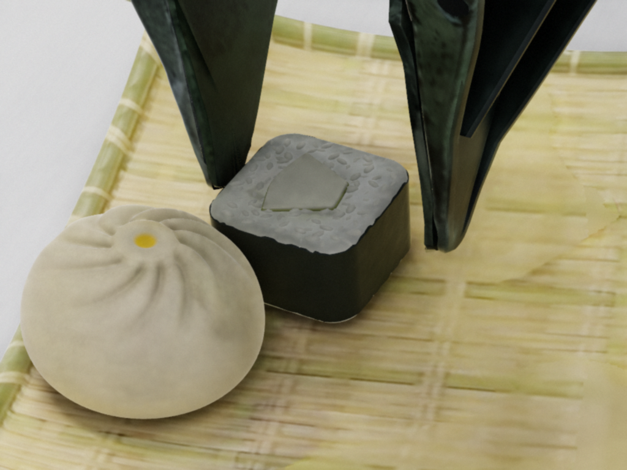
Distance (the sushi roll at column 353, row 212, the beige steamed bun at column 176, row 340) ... 2.4 in.
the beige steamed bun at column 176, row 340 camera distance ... 19.2 in.
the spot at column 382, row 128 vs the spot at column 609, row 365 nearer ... The spot at column 609, row 365.
